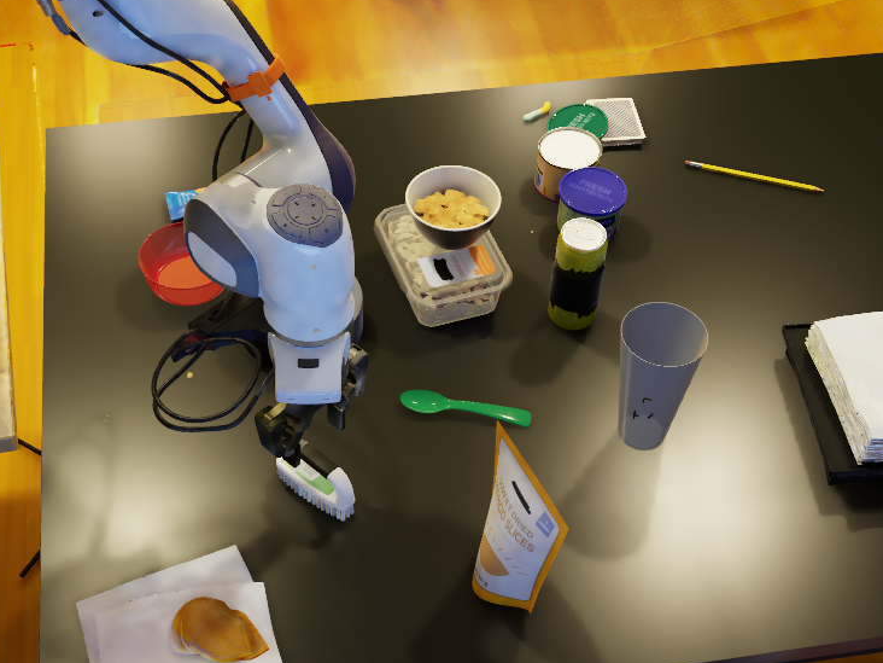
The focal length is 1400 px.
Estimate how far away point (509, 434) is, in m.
1.63
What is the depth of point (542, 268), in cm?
181.5
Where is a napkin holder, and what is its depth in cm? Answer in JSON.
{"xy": [836, 459], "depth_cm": 156.7}
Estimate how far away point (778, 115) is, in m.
2.03
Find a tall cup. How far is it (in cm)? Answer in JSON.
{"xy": [647, 382], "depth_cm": 150.7}
